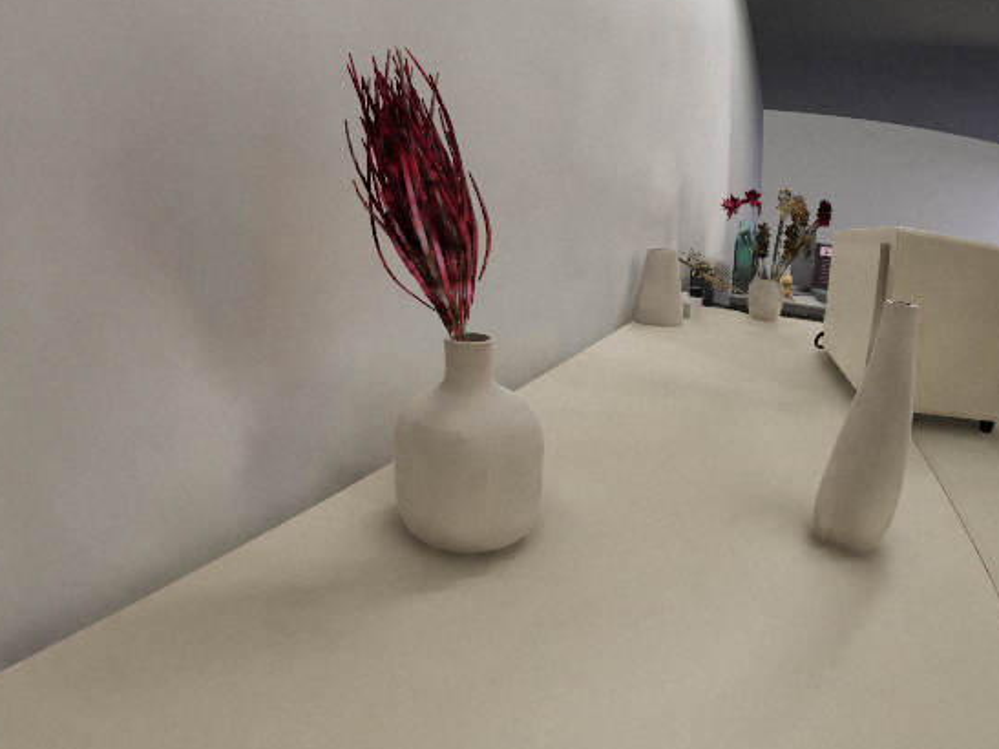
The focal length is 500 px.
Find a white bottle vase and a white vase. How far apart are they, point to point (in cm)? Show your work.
White bottle vase: pixel (466, 433), depth ~ 21.2 cm
White vase: pixel (660, 309), depth ~ 78.9 cm
Gap in the image plane ~ 25.2 cm
Depth gap = 78.9 - 21.2 = 57.7 cm
Distance = sqrt(gap in the image plane**2 + depth gap**2) = sqrt(25.2**2 + 57.7**2) = 63.0 cm
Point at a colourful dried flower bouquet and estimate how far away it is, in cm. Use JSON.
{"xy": [789, 209], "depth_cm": 78.2}
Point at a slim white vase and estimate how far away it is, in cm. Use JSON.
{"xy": [855, 506], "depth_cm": 20.7}
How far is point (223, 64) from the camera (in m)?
0.185
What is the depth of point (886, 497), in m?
0.200
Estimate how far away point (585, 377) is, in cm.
51.4
